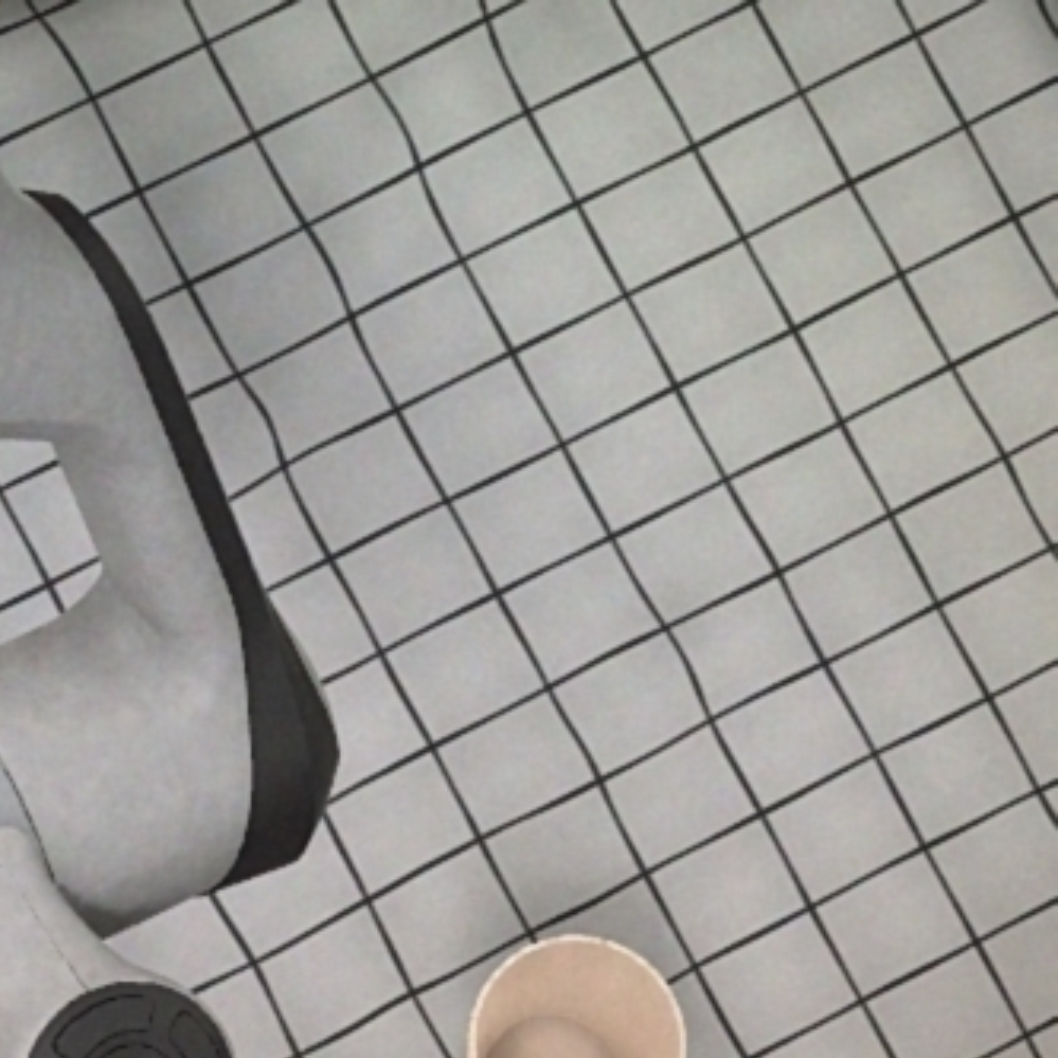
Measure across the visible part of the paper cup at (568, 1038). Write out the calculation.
Physical size ≈ 7.5 cm
Endpoints: (467, 1038), (686, 1038)
Size in pixels = 686 - 467 = 219 px
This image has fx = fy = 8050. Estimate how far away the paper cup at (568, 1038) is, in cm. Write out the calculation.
Depth = focal length × physical size / size in pixels = 8050 × 7.5 / 219 = 275.7 cm
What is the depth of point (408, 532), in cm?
286.7
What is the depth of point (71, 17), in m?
2.906
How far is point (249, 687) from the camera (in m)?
2.443
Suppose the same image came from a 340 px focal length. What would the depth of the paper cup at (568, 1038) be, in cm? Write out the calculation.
Depth = focal length × physical size / size in pixels = 340 × 7.5 / 219 = 11.6 cm
